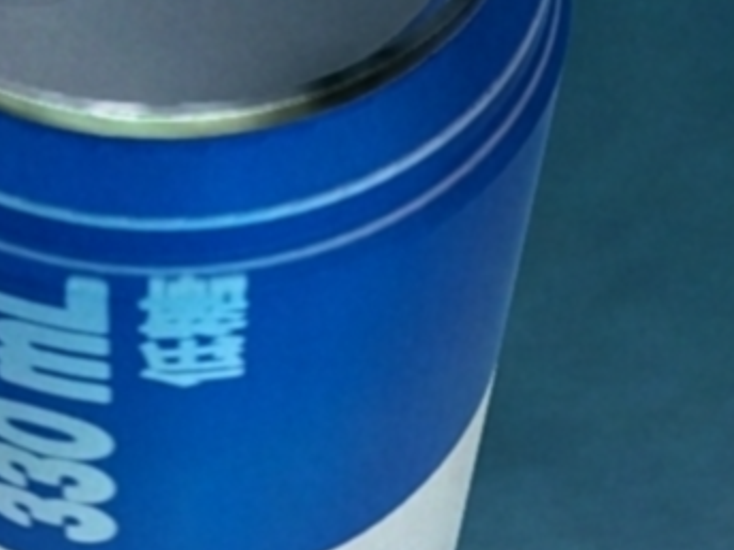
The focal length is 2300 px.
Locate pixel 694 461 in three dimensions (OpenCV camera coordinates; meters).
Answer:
(0.043, 0.025, 0.312)

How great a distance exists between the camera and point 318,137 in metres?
0.161

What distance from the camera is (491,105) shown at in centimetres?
17.0

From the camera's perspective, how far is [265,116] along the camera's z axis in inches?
6.17

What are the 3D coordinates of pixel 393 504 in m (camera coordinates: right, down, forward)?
(0.002, 0.020, 0.204)

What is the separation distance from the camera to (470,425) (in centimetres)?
21.0

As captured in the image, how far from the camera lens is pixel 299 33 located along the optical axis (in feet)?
0.542

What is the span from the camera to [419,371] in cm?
18.7

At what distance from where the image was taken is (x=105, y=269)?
163mm

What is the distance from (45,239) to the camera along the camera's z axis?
6.38 inches

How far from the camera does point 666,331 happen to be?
286mm

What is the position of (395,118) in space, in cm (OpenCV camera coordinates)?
(0.2, -1.1, 16.4)
